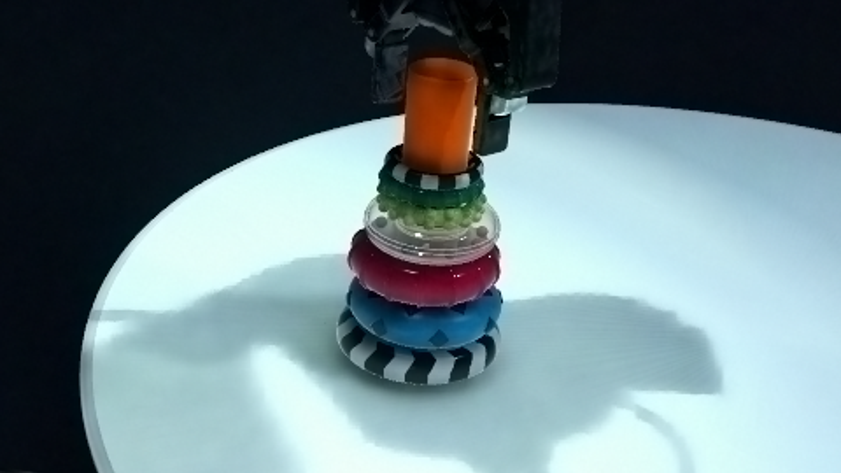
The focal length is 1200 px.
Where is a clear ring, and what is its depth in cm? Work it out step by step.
Position in the image: (410, 244)
Opposite edges: (364, 228), (499, 235)
Size in the image = √((499 - 364)² + (235 - 228)²) = 135 px
Actual size ≈ 8.1 cm
Depth = focal length · actual size / size in the image = 1200 · 8.1 / 135 = 72.0 cm
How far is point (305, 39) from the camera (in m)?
1.83
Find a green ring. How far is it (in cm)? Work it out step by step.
Position in the image: (412, 198)
Opposite edges: (378, 182), (479, 197)
Size in the image = √((479 - 378)² + (197 - 182)²) = 102 px
Actual size ≈ 6.1 cm
Depth = focal length · actual size / size in the image = 1200 · 6.1 / 102 = 71.8 cm
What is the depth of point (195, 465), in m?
0.66
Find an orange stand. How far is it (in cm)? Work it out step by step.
Position in the image: (447, 137)
Opposite edges: (432, 173), (445, 58)
Size in the image = √((445 - 432)² + (173 - 58)²) = 116 px
Actual size ≈ 6.8 cm
Depth = focal length · actual size / size in the image = 1200 · 6.8 / 116 = 70.3 cm
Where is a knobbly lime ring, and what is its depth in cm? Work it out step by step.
Position in the image: (445, 218)
Opposite edges: (378, 205), (483, 212)
Size in the image = √((483 - 378)² + (212 - 205)²) = 105 px
Actual size ≈ 6.3 cm
Depth = focal length · actual size / size in the image = 1200 · 6.3 / 105 = 72.0 cm
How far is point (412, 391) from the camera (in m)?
0.74
